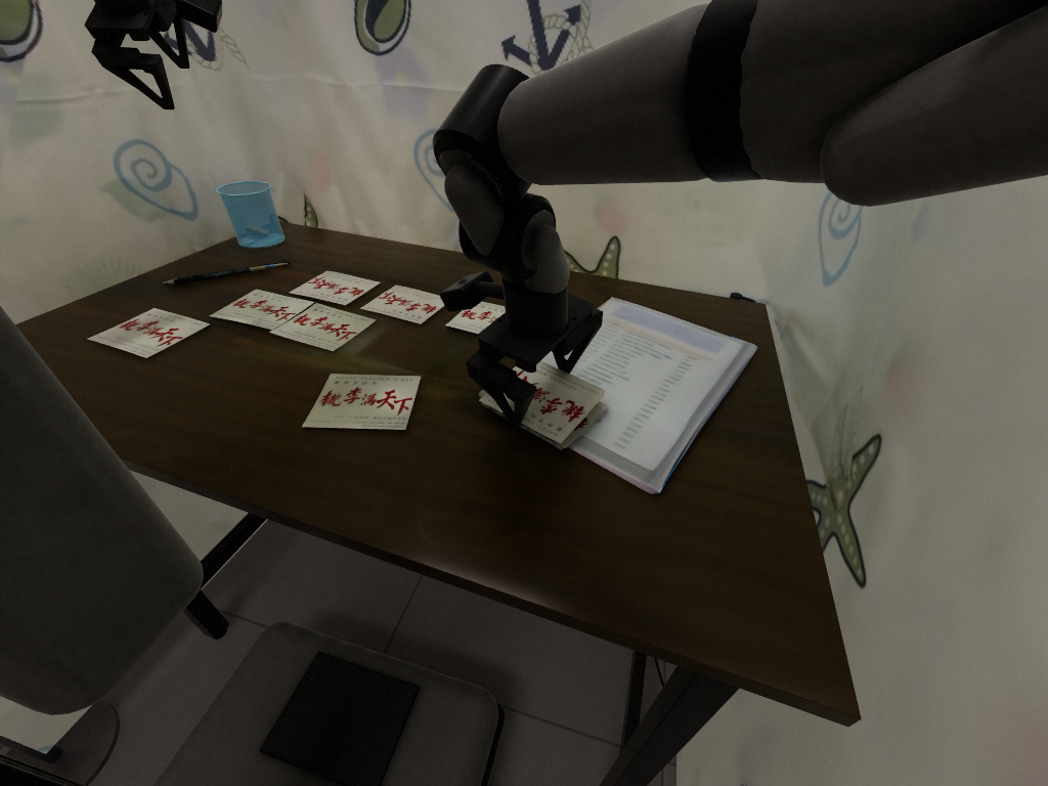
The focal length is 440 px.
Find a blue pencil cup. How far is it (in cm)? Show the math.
Position in the image: (247, 211)
Endpoints: (241, 182), (259, 248)
Span in pixels = sqrt((259 - 241)**2 + (248 - 182)**2) = 68 px
Actual span ~ 12.8 cm
Depth = focal length * actual span / span in pixels = 440 * 12.8 / 68 = 82.8 cm
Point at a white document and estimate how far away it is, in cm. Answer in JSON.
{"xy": [628, 353], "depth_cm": 58.7}
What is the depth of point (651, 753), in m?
0.532
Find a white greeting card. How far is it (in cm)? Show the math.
Position in the image: (364, 405)
Endpoints: (316, 400), (413, 403)
Span in pixels = sqrt((413 - 316)**2 + (403 - 400)**2) = 97 px
Actual span ~ 10.8 cm
Depth = focal length * actual span / span in pixels = 440 * 10.8 / 97 = 49.0 cm
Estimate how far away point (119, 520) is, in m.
0.227
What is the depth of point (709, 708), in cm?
41.5
